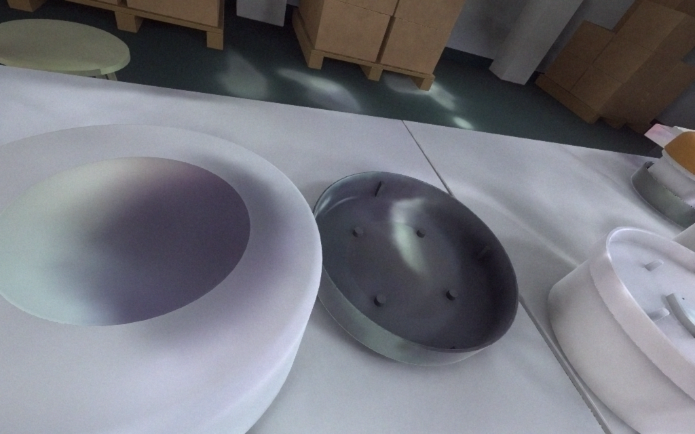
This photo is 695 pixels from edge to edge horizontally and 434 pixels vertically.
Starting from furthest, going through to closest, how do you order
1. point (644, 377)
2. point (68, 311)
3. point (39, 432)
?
1. point (644, 377)
2. point (68, 311)
3. point (39, 432)

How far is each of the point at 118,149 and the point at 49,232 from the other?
0.058 m

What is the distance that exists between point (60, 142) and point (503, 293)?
308 millimetres

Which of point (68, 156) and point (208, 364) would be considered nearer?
point (208, 364)

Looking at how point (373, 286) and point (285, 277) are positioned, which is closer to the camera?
point (285, 277)

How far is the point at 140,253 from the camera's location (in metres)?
0.126

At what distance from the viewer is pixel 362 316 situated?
0.623 ft

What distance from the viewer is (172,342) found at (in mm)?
108

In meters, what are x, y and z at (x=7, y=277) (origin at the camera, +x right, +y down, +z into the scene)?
(-0.116, 0.021, 0.107)

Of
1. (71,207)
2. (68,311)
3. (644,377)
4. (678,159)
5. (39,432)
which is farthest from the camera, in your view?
(678,159)

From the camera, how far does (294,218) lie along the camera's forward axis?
16.5cm

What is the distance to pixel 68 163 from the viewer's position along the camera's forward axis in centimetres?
14.7

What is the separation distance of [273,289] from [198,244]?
0.039 meters

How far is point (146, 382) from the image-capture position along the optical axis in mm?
99

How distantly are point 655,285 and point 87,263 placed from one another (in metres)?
0.385

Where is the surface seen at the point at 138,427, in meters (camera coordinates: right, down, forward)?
(-0.061, 0.062, 0.092)

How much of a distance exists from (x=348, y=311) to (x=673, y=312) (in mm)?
257

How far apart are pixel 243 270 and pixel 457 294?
0.617ft

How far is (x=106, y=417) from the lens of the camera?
3.57 inches

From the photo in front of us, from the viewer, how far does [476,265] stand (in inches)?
11.65

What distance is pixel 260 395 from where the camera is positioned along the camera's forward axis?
0.134 metres

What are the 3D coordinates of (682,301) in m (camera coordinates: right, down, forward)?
(0.261, 0.066, 0.243)
